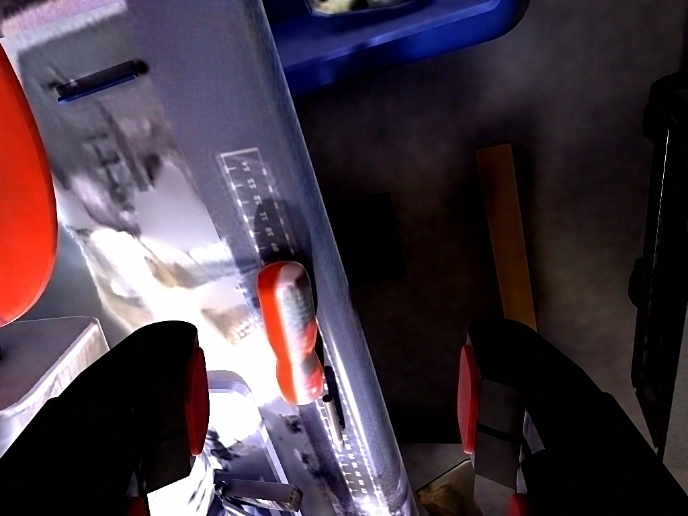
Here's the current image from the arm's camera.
true distance the orange handled short screwdriver at (286, 336) to the dark thin bar at (117, 82) = 16 centimeters.
the orange handled short screwdriver at (286, 336) distance from viewpoint = 29 centimeters.
the surface at (614, 320) ↔ the surface at (568, 289) distance = 13 centimeters.
line length the surface at (406, 476) to the surface at (549, 480) = 33 centimeters.
the surface at (201, 324) z-depth = 34 centimeters.
the surface at (63, 483) z distance from camera = 12 centimeters.
